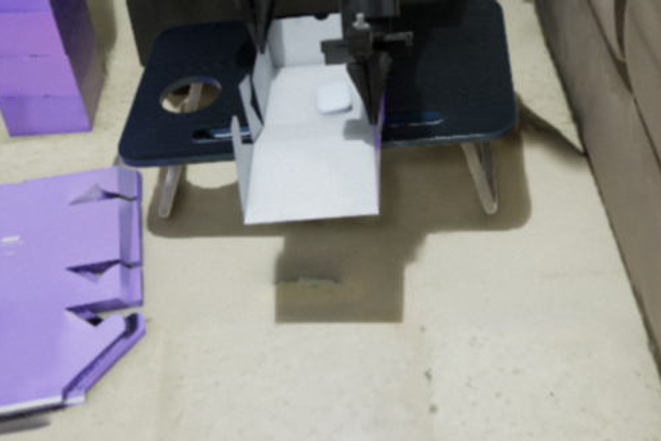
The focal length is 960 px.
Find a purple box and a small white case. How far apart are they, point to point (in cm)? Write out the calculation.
Purple box: pixel (58, 117), depth ≈ 160.1 cm
Small white case: pixel (337, 102), depth ≈ 127.9 cm
Difference across the image ≈ 47.2 cm
Depth difference = 160.1 - 127.9 = 32.2 cm
Straight-line distance = √(difference across the image² + depth difference²) = √(47.2² + 32.2²) = 57.1 cm
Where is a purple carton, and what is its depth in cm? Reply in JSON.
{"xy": [39, 70], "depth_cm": 153.8}
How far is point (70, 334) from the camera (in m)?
1.26
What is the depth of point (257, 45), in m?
1.29
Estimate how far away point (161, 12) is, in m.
1.57
